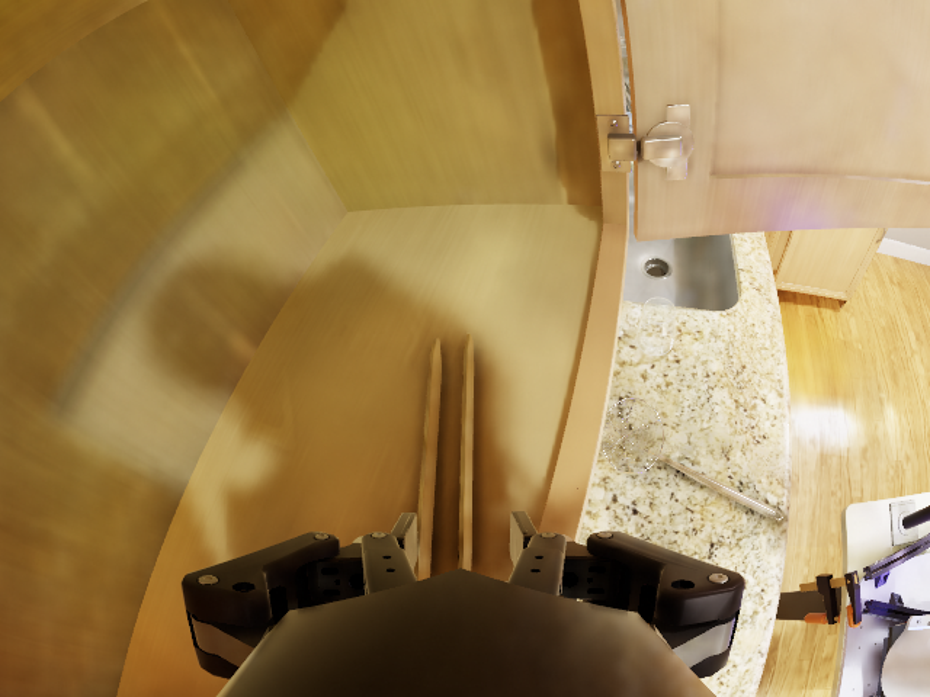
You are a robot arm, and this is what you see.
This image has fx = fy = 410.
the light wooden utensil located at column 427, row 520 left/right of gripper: Left
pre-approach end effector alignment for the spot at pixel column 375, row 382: 0.06 m to the left, then 0.07 m up
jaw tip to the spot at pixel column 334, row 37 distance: 0.35 m
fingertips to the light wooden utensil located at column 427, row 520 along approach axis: 0.03 m
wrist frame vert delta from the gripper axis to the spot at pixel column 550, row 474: 0.02 m up
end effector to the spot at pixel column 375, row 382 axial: 0.10 m
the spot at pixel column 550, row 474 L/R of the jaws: Right
